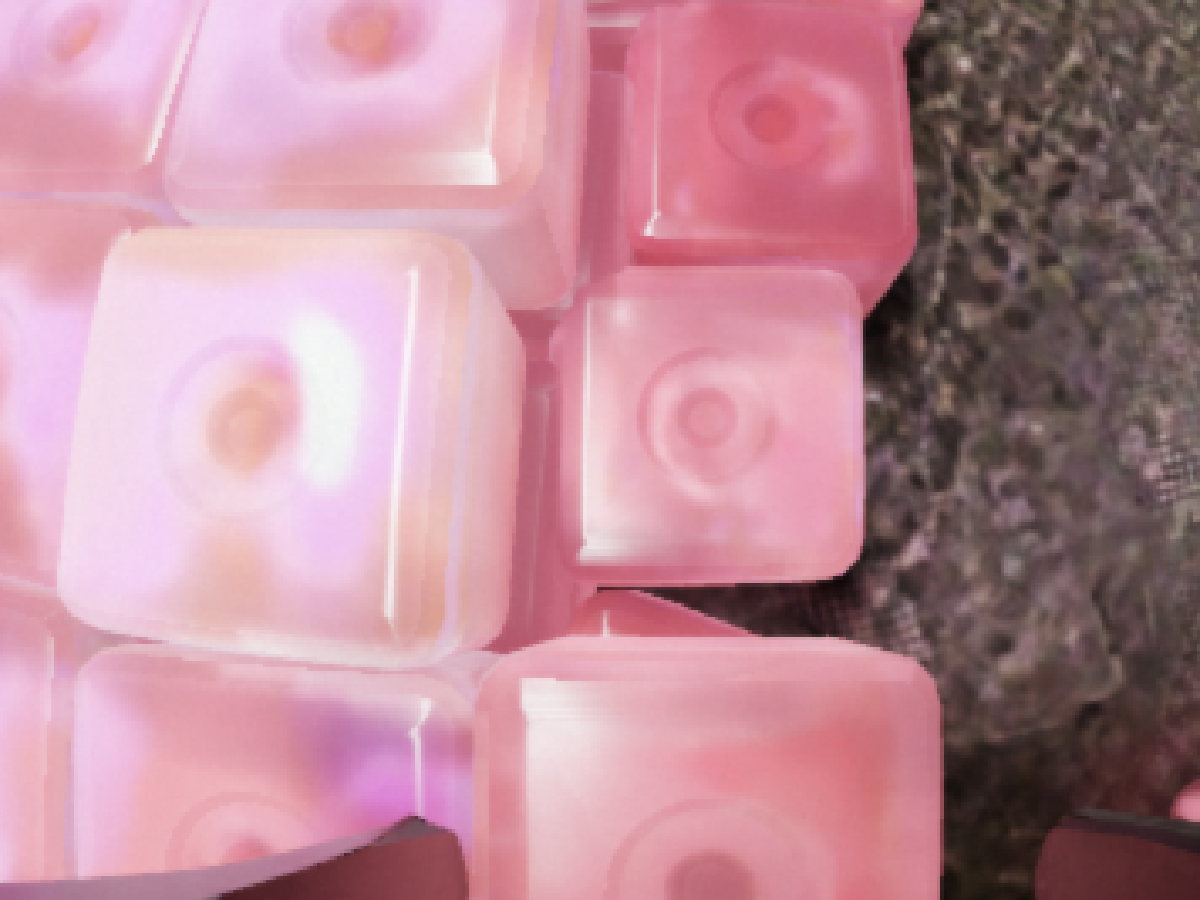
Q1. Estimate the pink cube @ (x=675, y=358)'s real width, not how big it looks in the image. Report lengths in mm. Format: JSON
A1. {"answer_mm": 52}

